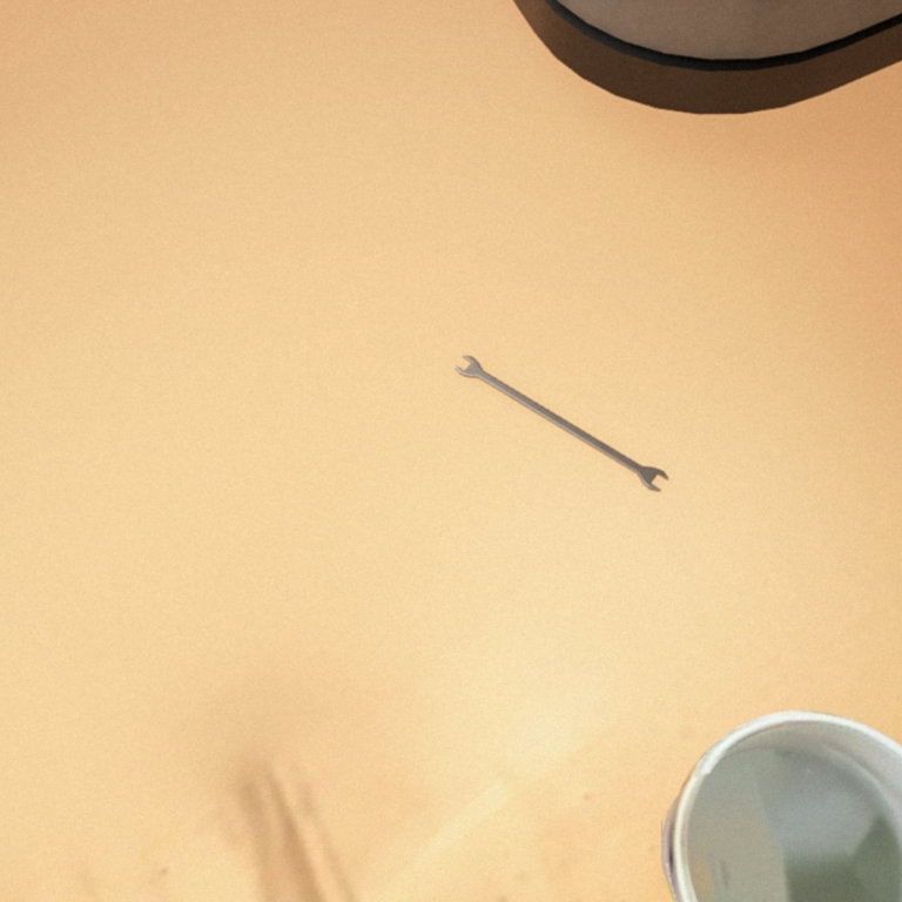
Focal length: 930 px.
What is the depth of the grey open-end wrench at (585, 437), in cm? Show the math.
Actual span ≈ 14.9 cm
Edge pixels: (467, 367), (654, 478)
Span in pixels = sqrt((654 - 467)^2 + (478 - 367)^2) = 217 px
Depth = focal length * actual span / span in pixels = 930 * 14.9 / 217 = 63.9 cm
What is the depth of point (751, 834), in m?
0.457
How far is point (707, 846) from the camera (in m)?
0.457
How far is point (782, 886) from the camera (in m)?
0.447
